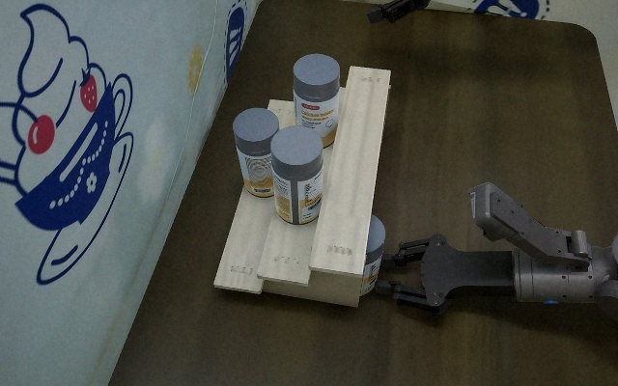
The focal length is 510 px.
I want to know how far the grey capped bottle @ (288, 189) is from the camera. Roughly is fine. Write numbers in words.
Fifty-two centimetres
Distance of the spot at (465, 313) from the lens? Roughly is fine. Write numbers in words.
Sixty centimetres
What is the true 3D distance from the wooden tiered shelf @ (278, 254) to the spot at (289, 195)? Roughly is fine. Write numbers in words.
Seven centimetres
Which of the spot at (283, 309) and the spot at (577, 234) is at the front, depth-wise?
The spot at (577, 234)
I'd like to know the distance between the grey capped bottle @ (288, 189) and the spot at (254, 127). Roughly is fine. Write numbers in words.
Nine centimetres
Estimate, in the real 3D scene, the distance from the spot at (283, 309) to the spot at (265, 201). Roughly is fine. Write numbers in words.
Thirteen centimetres
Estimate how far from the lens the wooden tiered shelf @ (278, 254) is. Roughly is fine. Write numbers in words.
Fifty-five centimetres
